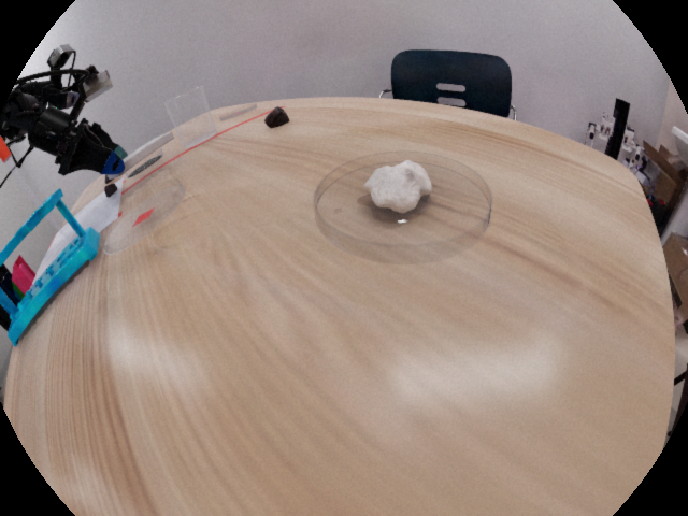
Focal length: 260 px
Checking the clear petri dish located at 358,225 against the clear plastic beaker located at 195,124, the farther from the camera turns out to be the clear plastic beaker.
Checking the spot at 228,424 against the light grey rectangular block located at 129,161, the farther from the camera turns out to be the light grey rectangular block located at 129,161.
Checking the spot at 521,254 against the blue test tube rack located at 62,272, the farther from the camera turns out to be the blue test tube rack located at 62,272.
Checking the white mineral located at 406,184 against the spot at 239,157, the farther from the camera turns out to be the spot at 239,157.
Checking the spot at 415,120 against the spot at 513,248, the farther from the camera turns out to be the spot at 415,120.
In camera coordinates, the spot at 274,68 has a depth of 91.0 cm.
